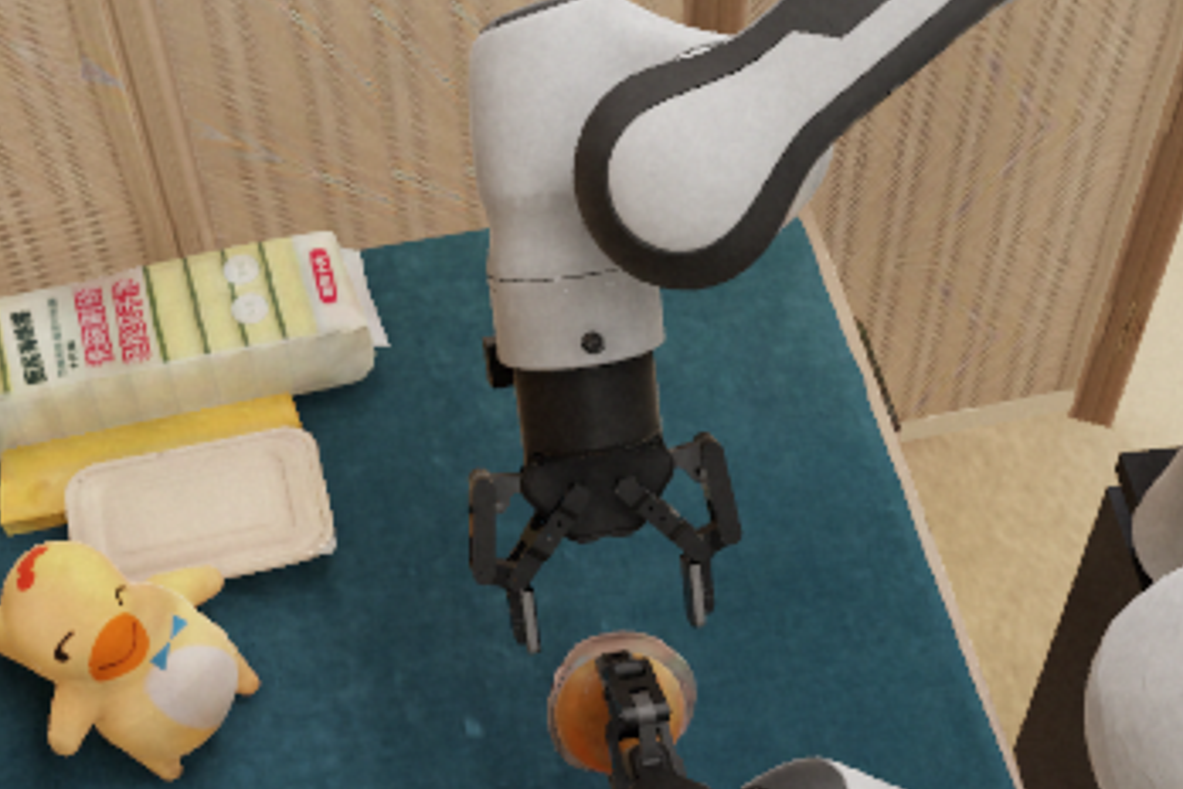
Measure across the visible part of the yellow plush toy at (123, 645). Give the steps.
True size ~ 17.1 cm
Opposite edges: (32, 547), (208, 737)
Apparent size = sqrt((208 - 32)**2 + (737 - 547)**2) = 259 px
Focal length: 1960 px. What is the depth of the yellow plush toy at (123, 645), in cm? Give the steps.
Distance = focal length * true size / apparent size = 1960 * 17.1 / 259 = 129.4 cm
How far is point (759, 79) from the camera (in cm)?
84.3
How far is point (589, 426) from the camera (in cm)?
101.2
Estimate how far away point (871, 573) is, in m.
1.405
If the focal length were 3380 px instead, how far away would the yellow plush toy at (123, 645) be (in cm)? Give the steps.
Distance = focal length * true size / apparent size = 3380 * 17.1 / 259 = 223.2 cm
